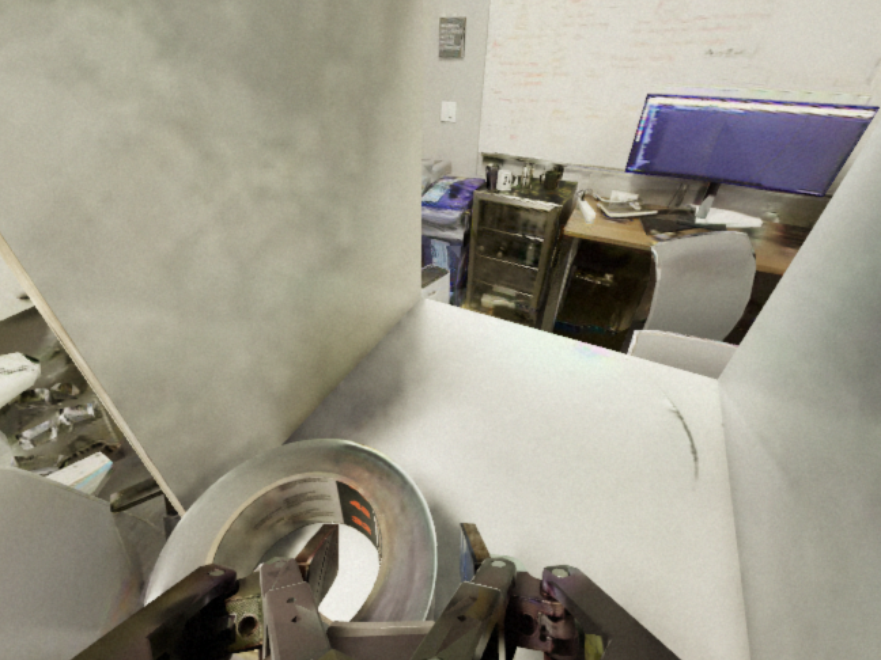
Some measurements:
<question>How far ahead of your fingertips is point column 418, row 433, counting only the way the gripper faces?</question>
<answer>117 mm</answer>
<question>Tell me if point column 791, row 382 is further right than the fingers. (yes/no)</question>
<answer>yes</answer>
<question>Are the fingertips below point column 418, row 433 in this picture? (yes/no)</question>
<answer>yes</answer>
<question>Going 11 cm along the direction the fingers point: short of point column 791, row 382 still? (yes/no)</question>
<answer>no</answer>
